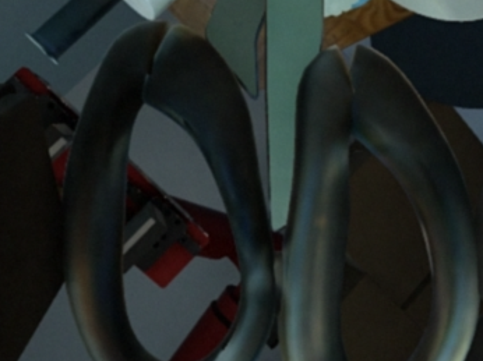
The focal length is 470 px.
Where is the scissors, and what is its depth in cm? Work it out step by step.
Pixel: (157, 53)
Opposite edges: (72, 140), (446, 140)
Size in the image = 446 - 72 = 374 px
Physical size ≈ 5.3 cm
Depth = focal length · physical size / size in the image = 470 · 5.3 / 374 = 6.7 cm
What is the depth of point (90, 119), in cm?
6.6
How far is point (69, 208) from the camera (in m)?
0.066
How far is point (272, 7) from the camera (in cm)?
7.1
